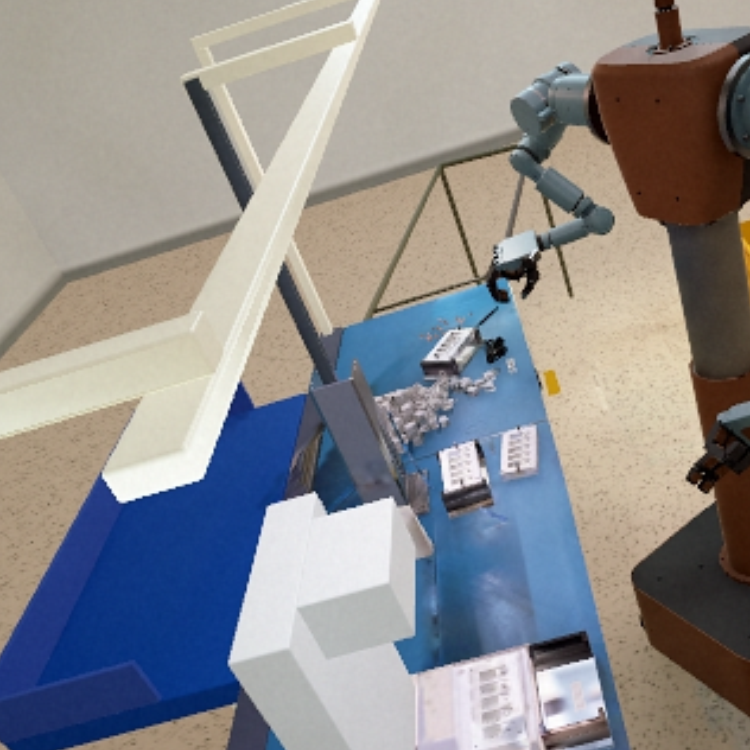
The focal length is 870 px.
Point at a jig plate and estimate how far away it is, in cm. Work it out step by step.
Position in the image: (506, 696)
Edge pixels: (469, 710), (524, 704)
Apparent span = √((524 − 469)² + (710 − 704)²) = 55 px
Physical span ≈ 7.9 cm
Depth = focal length × physical span / apparent span = 870 × 7.9 / 55 = 125.0 cm
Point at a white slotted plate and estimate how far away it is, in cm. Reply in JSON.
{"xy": [518, 461], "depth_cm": 179.4}
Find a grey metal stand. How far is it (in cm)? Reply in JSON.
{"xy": [378, 468], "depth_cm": 171.7}
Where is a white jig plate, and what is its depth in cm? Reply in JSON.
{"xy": [454, 466], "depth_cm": 178.7}
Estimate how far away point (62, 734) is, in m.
1.532
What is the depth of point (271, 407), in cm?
233.2
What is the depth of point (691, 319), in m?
1.752
